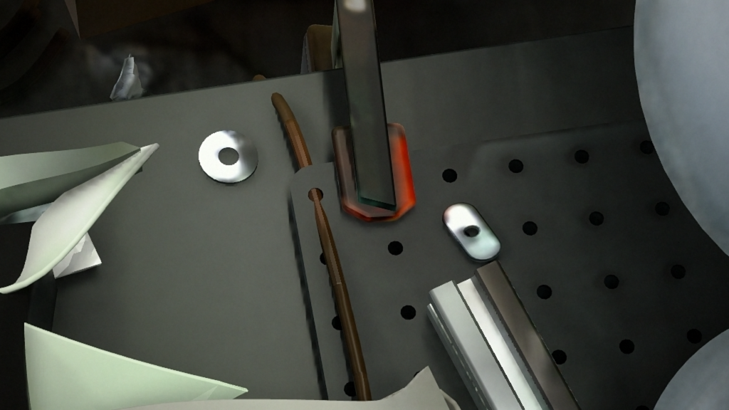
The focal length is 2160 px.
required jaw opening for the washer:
2.2 centimetres
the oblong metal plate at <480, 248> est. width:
1.3 centimetres
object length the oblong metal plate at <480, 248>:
2.6 centimetres
